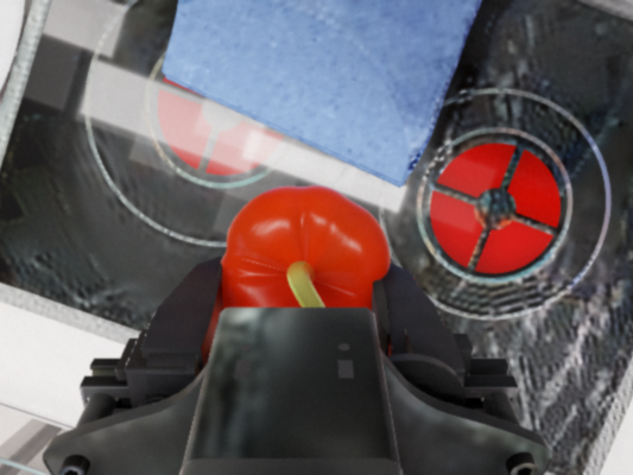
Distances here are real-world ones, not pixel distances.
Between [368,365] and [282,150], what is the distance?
149 millimetres

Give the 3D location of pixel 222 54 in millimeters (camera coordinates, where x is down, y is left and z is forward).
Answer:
(-69, 35, 219)

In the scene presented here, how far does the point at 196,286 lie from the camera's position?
149 millimetres

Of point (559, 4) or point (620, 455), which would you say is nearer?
point (559, 4)

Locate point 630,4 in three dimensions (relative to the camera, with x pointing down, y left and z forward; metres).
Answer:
(-0.089, -0.119, 0.222)

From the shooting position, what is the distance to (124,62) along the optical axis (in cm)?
22.3

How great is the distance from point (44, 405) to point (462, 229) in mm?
186

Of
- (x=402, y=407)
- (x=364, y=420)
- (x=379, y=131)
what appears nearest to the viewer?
(x=364, y=420)

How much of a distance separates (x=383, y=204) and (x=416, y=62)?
5.5cm

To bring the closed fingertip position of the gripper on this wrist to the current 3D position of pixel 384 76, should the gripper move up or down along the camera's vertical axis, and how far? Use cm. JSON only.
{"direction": "up", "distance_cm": 7.6}

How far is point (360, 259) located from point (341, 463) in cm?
8.6

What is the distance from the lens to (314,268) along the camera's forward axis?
0.158m

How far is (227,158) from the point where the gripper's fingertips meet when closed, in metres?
0.077

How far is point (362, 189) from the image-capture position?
229 millimetres

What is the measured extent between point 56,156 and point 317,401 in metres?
0.185

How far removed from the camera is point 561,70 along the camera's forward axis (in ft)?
0.738

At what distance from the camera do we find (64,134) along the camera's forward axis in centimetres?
22.6

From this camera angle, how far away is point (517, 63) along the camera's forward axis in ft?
0.736

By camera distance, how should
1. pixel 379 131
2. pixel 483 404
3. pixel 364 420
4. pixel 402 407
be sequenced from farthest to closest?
pixel 379 131 > pixel 483 404 > pixel 402 407 > pixel 364 420

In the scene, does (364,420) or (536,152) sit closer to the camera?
(364,420)

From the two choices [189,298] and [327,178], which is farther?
[327,178]

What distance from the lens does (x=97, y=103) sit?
225mm

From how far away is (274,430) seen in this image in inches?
3.06

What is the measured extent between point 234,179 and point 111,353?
8.8 centimetres

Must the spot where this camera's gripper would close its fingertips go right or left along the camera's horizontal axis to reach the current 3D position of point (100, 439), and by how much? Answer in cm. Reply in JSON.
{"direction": "left", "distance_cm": 3.8}

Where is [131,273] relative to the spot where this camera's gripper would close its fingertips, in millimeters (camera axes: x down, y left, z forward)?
(-1, 70, 57)

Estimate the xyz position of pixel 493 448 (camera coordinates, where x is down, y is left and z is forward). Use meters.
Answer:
(0.041, -0.035, 0.114)
